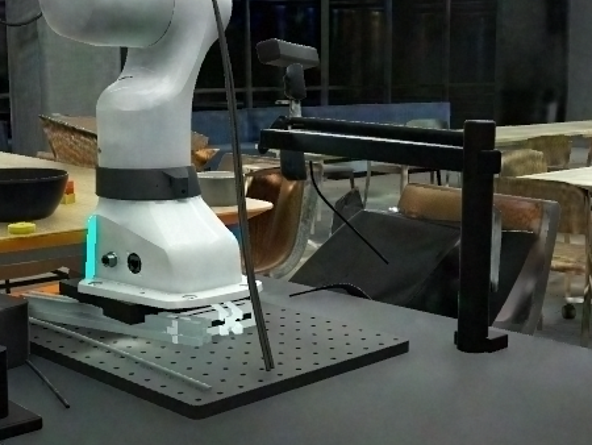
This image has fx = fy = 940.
**What's the as-the-crow-flies distance from the spot at <132, 112> to the black bowl located at <21, 203>?
A) 71 mm
B) 398 mm
C) 126 mm
D) 224 mm**
B)

**What's the as-the-crow-flies distance from the spot at <74, 119> to the spot at <486, 221>?
A) 3166 mm
B) 1547 mm
C) 2213 mm
D) 4528 mm**
B)

**What's the as-the-crow-flies distance from the spot at <121, 119> to the spot at <476, 233>?
A) 852 mm
B) 415 mm**
B)

**What's the as-the-crow-flies distance from the spot at <372, 258> to the spot at <149, 9>?
A) 388 mm
B) 773 mm**
B)

**Quick one: depth of the black bowl located at <21, 203>?
A) 2338 mm
B) 6723 mm
C) 3964 mm
D) 1378 mm**
D)

